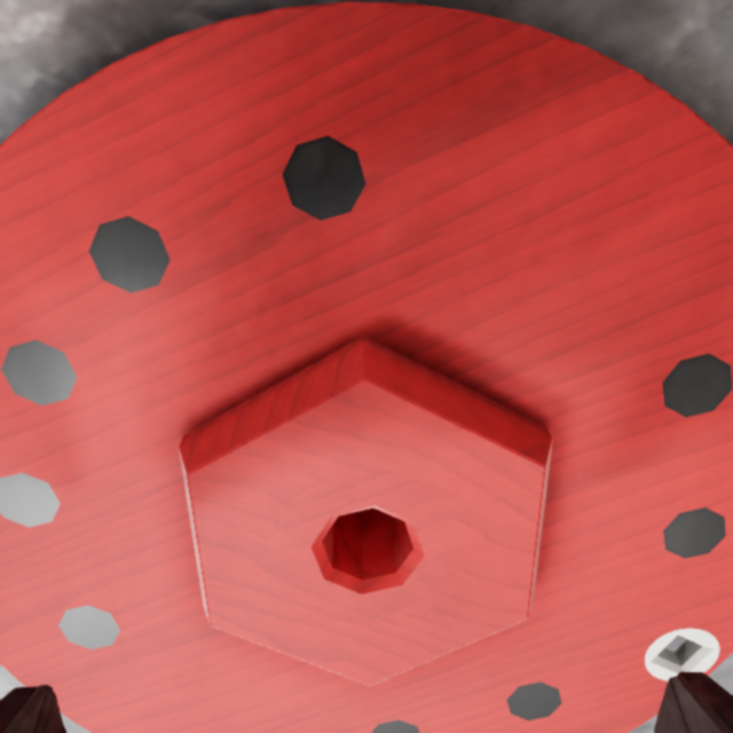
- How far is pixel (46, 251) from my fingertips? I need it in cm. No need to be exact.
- roughly 8 centimeters
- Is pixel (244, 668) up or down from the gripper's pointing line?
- down
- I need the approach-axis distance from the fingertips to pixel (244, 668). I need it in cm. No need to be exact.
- roughly 4 centimeters
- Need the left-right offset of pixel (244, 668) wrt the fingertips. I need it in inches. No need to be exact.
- 1 inch left
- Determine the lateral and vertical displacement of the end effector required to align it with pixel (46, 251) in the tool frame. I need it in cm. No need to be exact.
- 5 centimeters to the left, then 6 centimeters up
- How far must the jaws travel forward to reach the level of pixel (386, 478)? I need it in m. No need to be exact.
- roughly 0.03 meters
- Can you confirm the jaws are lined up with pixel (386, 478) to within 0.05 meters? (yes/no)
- yes
